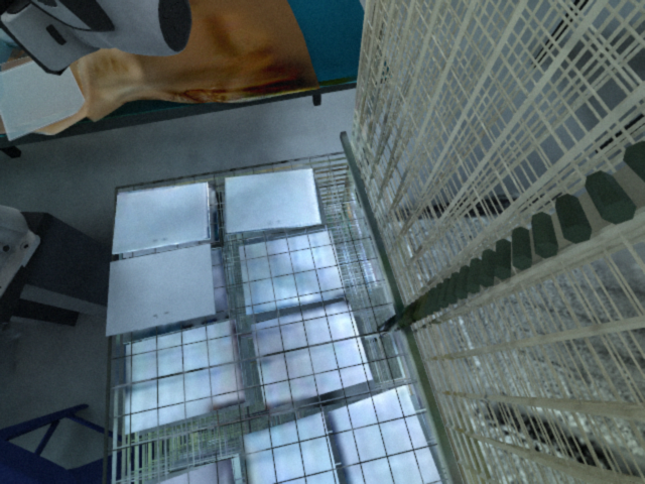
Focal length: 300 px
Of the wire rack at (x=607, y=231) and the white sheet at (x=159, y=214), the camera is closer to the wire rack.
Depth comparison of the point at (x=616, y=192) and the point at (x=141, y=295): the farther is the point at (x=141, y=295).
The range from the camera to the point at (x=563, y=468) is 28.0cm.
The estimated depth of the point at (x=23, y=476) from the camera is 66.5cm.
Between the point at (x=69, y=133) and the point at (x=53, y=13), the one that comes first in depth is the point at (x=53, y=13).
In camera coordinates, the point at (x=172, y=17) has a depth of 34.5cm.
From the white sheet at (x=159, y=214) to the wire rack at (x=607, y=231) it is 83.4cm.
The vector from the point at (x=53, y=13) to the point at (x=69, y=133) has a length of 49.0cm.
